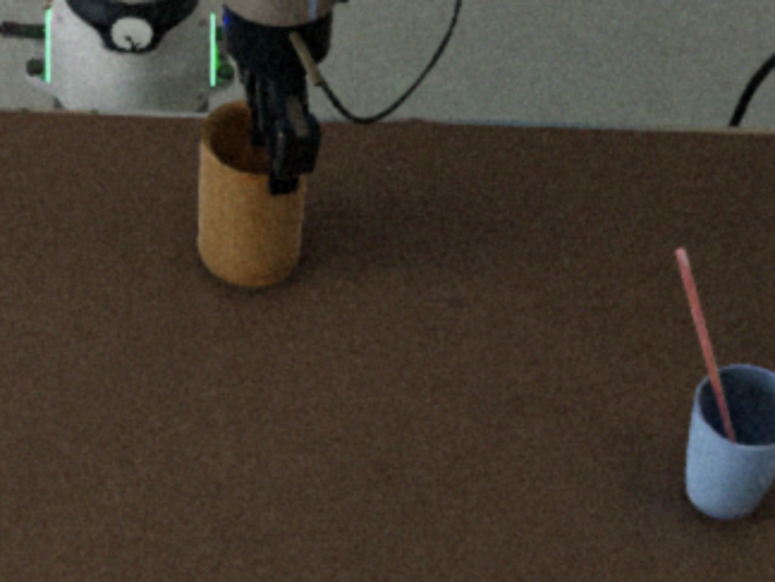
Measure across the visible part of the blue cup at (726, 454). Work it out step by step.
Physical size ≈ 12.0 cm
Edge pixels: (701, 512), (765, 369)
Apparent size = √((765 − 701)² + (512 − 369)²) = 157 px
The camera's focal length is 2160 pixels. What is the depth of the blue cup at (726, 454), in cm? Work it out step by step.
Distance from the camera = focal length × physical size ÷ apparent size = 2160 × 12.0 ÷ 157 = 165.1 cm
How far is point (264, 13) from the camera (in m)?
1.44
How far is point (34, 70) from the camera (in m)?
1.94
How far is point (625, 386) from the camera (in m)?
1.70
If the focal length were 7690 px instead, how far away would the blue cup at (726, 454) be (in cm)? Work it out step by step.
Distance from the camera = focal length × physical size ÷ apparent size = 7690 × 12.0 ÷ 157 = 587.8 cm
